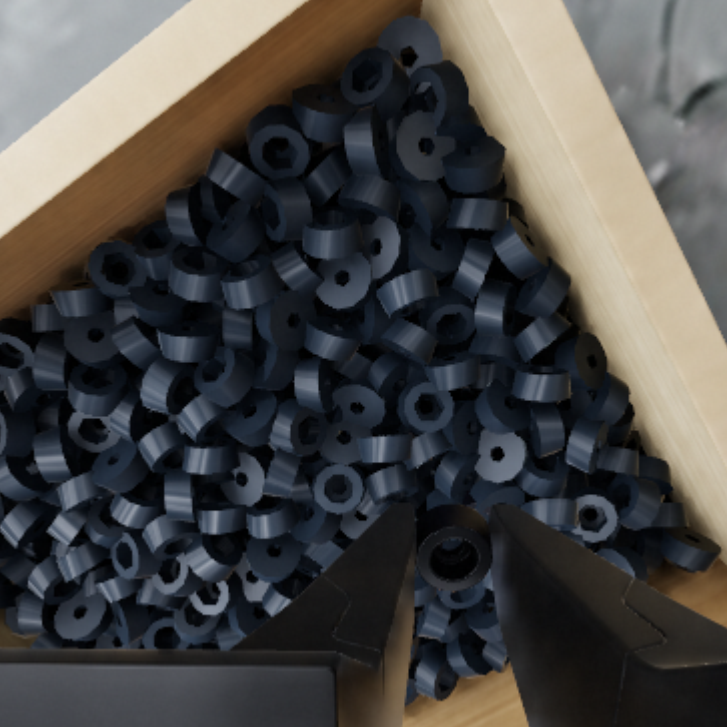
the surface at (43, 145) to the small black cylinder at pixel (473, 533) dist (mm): 102
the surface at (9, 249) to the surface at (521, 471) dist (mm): 131
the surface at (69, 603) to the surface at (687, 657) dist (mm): 178
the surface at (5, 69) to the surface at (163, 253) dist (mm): 90
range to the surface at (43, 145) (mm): 108
